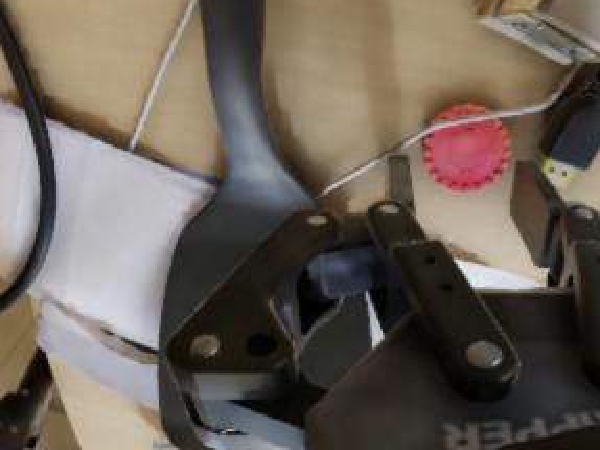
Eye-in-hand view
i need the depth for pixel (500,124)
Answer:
~156 millimeters
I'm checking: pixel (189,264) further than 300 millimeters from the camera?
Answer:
No
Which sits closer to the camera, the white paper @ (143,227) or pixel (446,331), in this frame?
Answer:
Pixel (446,331)
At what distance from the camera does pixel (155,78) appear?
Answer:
~166 millimeters
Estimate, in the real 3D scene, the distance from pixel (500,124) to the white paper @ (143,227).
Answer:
~141 millimeters
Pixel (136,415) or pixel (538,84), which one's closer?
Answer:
Pixel (538,84)
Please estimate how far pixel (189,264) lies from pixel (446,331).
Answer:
~132 millimeters
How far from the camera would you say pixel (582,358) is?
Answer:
~75 millimeters
